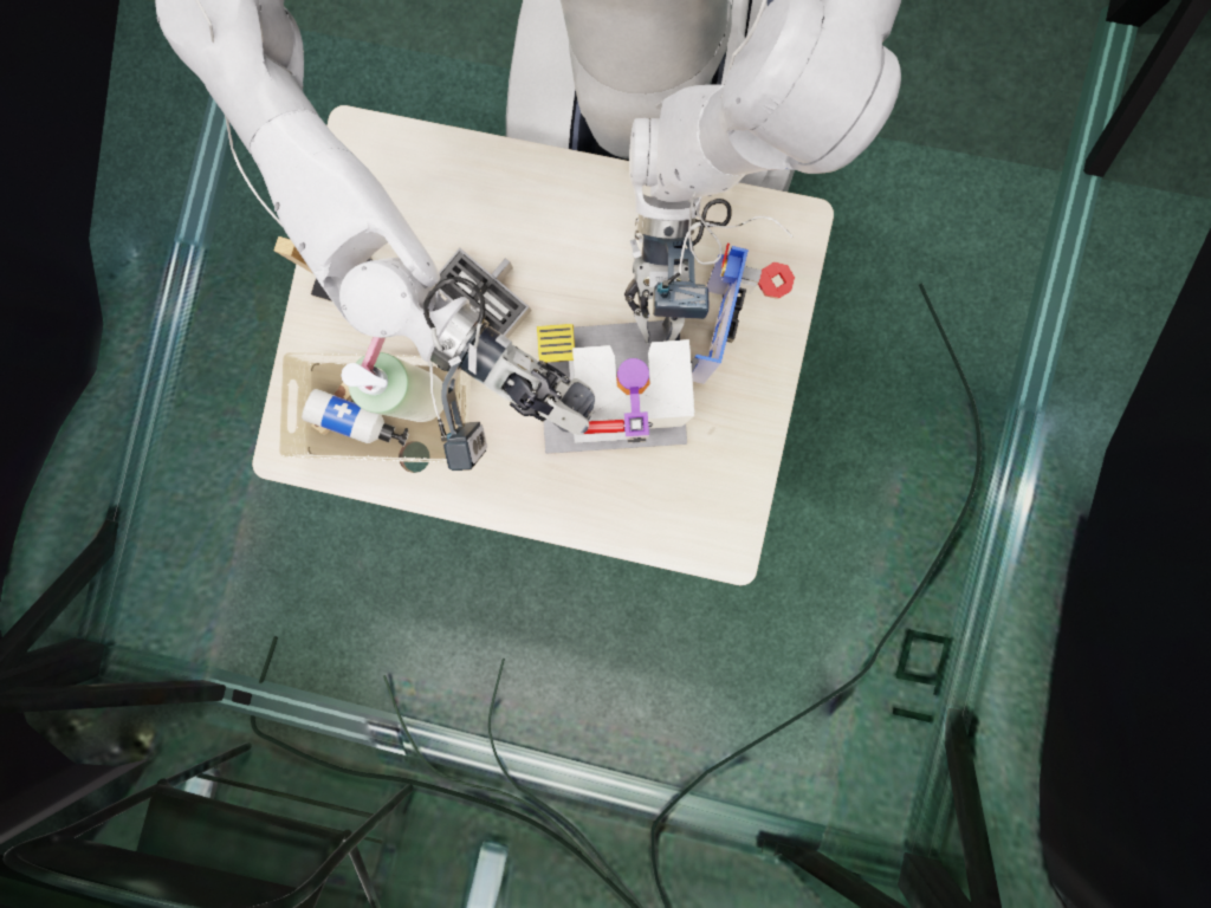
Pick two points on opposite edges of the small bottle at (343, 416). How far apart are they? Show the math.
Real size ≈ 14.9 cm
Edge pixels: (306, 403), (406, 439)
Size in the image = √((406 - 306)² + (439 - 403)²) = 106 px
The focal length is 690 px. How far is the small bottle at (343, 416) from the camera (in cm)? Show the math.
Distance from the camera = focal length × real size / size in the image = 690 × 14.9 / 106 = 97.0 cm
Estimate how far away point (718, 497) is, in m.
1.04
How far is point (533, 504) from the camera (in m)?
1.05
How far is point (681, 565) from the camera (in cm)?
103.8
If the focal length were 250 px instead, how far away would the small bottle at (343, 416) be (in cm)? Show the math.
Distance from the camera = focal length × real size / size in the image = 250 × 14.9 / 106 = 35.1 cm
